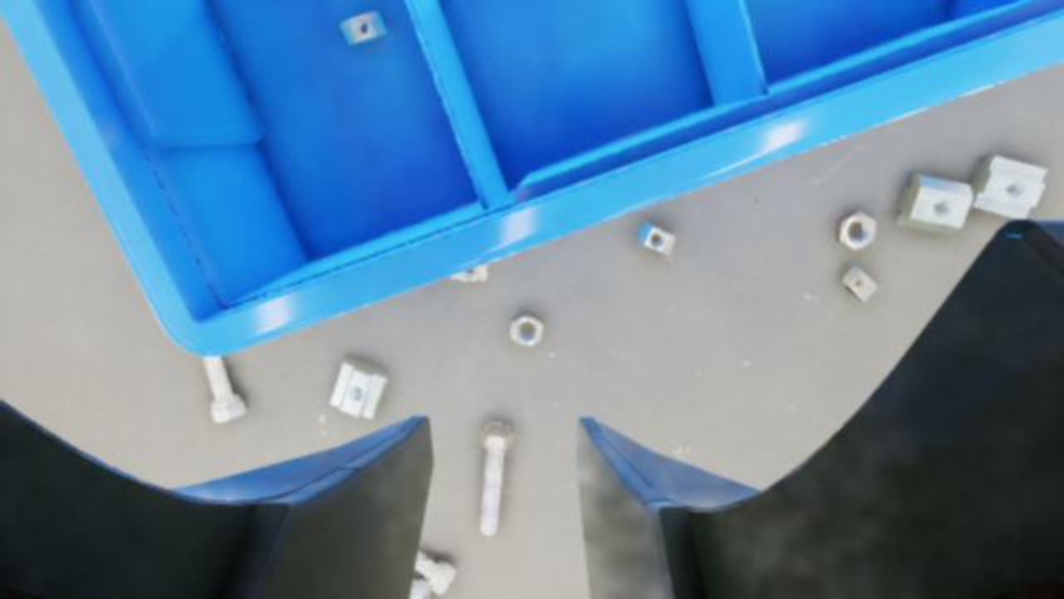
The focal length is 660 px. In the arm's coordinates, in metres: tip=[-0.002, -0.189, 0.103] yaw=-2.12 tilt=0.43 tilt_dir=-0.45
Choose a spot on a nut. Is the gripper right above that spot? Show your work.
Nut: pixel (1026, 185)
Where the gripper would land: (535, 268)
Gap right in the image ≈ 0.172 m
Gap up in the image ≈ 0.033 m
Image right, in the arm's axes = (cos(yaw), sin(yaw)) = (cos(-2.12), sin(-2.12)) = (-0.522, -0.853)
Image up, in the arm's axes = (-sin(yaw), cos(yaw)) = (0.853, -0.522)
Move = gap right × image right + gap up × image up = 0.172 × (-0.522, -0.853) + 0.033 × (0.853, -0.522) = (-0.062, -0.164) m
Target = tip + move = (-0.002, -0.189) + (-0.062, -0.164) = (-0.064, -0.353) m
Length of the move = √((-0.062)² + (-0.164)²) = 0.175 m
Lined up (within 0.02 m)? 0.175 ≥ 0.02, so no
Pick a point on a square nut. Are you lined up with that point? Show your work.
Square nut: pixel (368, 393)
Where the gripper would land: (535, 268)
Gap right in the image ≈ -0.067 m
Gap up in the image ≈ -0.049 m
Image right, in the arm's axes = (cos(yaw), sin(yaw)) = (cos(-2.12), sin(-2.12)) = (-0.522, -0.853)
Image up, in the arm's axes = (-sin(yaw), cos(yaw)) = (0.853, -0.522)
Move = gap right × image right + gap up × image up = -0.067 × (-0.522, -0.853) + (-0.049) × (0.853, -0.522) = (-0.007, 0.083) m
Target = tip + move = (-0.002, -0.189) + (-0.007, 0.083) = (-0.009, -0.106) m
Length of the move = √((-0.007)² + 0.083²) = 0.083 m
Lined up (within 0.02 m)? 0.083 ≥ 0.02, so no
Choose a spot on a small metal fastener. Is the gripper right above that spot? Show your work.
Small metal fastener: pixel (669, 240)
Where the gripper would land: (535, 268)
Gap right in the image ≈ 0.050 m
Gap up in the image ≈ 0.012 m
Image right, in the arm's axes = (cos(yaw), sin(yaw)) = (cos(-2.12), sin(-2.12)) = (-0.522, -0.853)
Image up, in the arm's axes = (-sin(yaw), cos(yaw)) = (0.853, -0.522)
Move = gap right × image right + gap up × image up = 0.050 × (-0.522, -0.853) + 0.012 × (0.853, -0.522) = (-0.016, -0.049) m
Target = tip + move = (-0.002, -0.189) + (-0.016, -0.049) = (-0.018, -0.238) m
Length of the move = √((-0.016)² + (-0.049)²) = 0.052 m
Lined up (within 0.02 m)? 0.052 ≥ 0.02, so no
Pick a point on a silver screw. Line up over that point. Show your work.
Silver screw: pixel (439, 584)
Where the gripper would land: (535, 268)
Gap right in the image ≈ -0.041 m
Gap up in the image ≈ -0.134 m
Image right, in the arm's axes = (cos(yaw), sin(yaw)) = (cos(-2.12), sin(-2.12)) = (-0.522, -0.853)
Image up, in the arm's axes = (-sin(yaw), cos(yaw)) = (0.853, -0.522)
Move = gap right × image right + gap up × image up = -0.041 × (-0.522, -0.853) + (-0.134) × (0.853, -0.522) = (-0.093, 0.105) m
Target = tip + move = (-0.002, -0.189) + (-0.093, 0.105) = (-0.095, -0.084) m
Length of the move = √((-0.093)² + 0.105²) = 0.140 m
Lined up already (within 0.02 m)? 0.140 ≥ 0.02, so no
